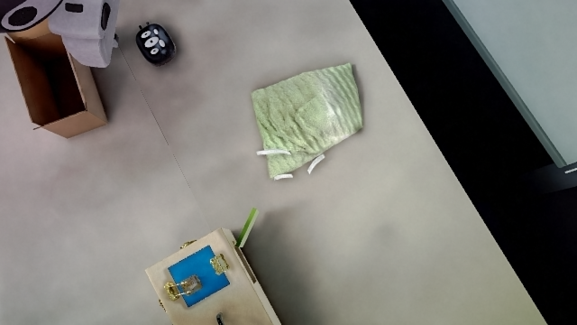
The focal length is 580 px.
Query: Given the wooden latch toy box located at [218, 275] and the light green cloth located at [290, 112], return the one closer to the camera. Use a full sentence.
Result: Checking the wooden latch toy box located at [218, 275] against the light green cloth located at [290, 112], the one with less depth is the wooden latch toy box.
Query: If you measured straight from the light green cloth located at [290, 112] to the black rounded gadget located at [153, 35] with a ruler, what would you get? Answer in centimetres. Use a full sentence.
Result: A string stretched from the light green cloth located at [290, 112] to the black rounded gadget located at [153, 35] would measure 25.9 cm.
Query: depth from camera for the point at [150, 87]
Answer in centimetres. Use a full sentence.
Result: The point at [150, 87] lies at roughly 97.5 cm from the camera.
Query: Measure the wooden latch toy box located at [218, 275] to the point at [530, 323], straight line. Answer in centimetres. Use a full sentence.
Result: The straight-line distance between the wooden latch toy box located at [218, 275] and the point at [530, 323] is 50.3 cm.
Query: Which sits further from the lens, the black rounded gadget located at [153, 35] or the point at [510, 224]? Use a full sentence.
Result: Comparing how far the point at [510, 224] and the black rounded gadget located at [153, 35] are from the camera, the farther is the point at [510, 224].
Query: From the camera, how far is the point at [198, 214]? Answer in centimetres. Use a full sentence.
Result: From where the picture was taken, the point at [198, 214] is about 94.5 cm away.
